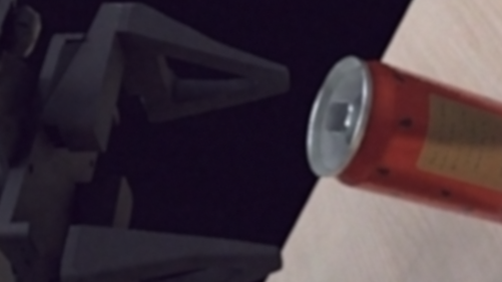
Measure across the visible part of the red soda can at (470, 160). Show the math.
Real span ≈ 5.5 cm
Edge pixels: (457, 215), (487, 95)
Span in pixels = sqrt((487 - 457)^2 + (215 - 95)^2) = 124 px
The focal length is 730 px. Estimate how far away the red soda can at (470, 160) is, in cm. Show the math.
Distance from the camera = focal length * real span / span in pixels = 730 * 5.5 / 124 = 32.4 cm
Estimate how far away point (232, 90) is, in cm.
35.0
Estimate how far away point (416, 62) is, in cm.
57.9
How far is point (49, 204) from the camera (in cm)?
29.7
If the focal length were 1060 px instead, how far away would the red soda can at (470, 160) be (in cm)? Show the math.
Distance from the camera = focal length * real span / span in pixels = 1060 * 5.5 / 124 = 47.0 cm
